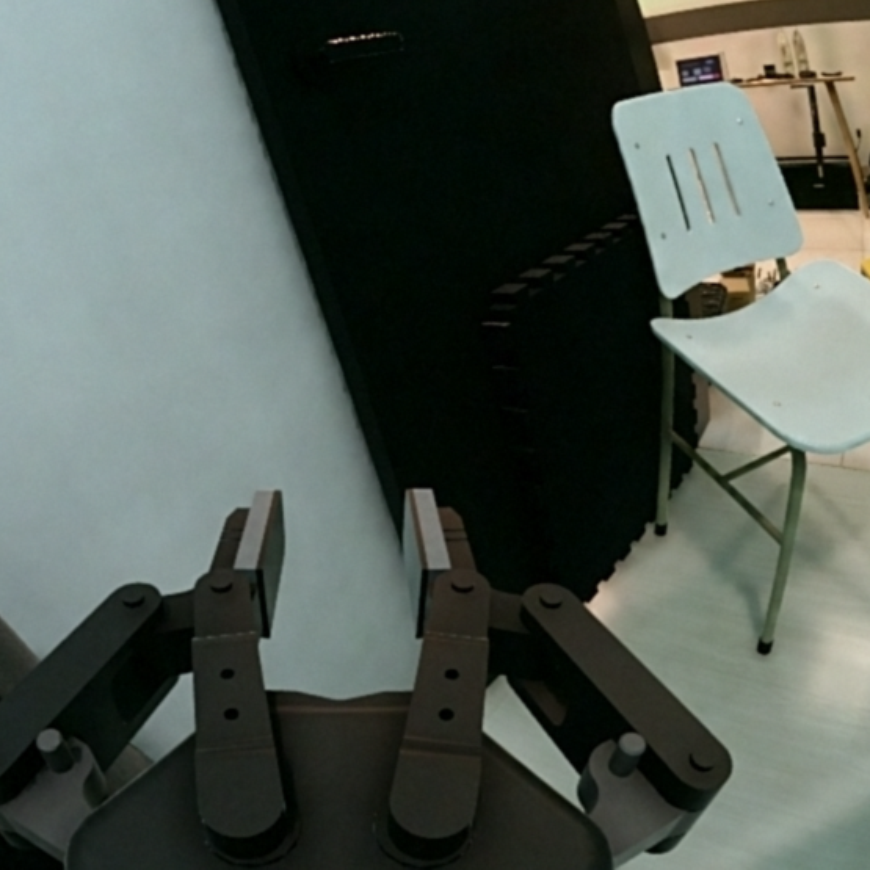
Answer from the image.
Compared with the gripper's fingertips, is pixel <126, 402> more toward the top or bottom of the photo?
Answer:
Top.
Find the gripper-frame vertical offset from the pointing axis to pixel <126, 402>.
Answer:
4.8 inches down.
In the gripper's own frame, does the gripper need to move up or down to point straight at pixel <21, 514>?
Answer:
Down.
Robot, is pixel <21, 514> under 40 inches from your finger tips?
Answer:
Yes.
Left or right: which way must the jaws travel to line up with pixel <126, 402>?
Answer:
Left.
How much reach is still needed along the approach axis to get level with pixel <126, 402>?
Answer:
14.5 inches.
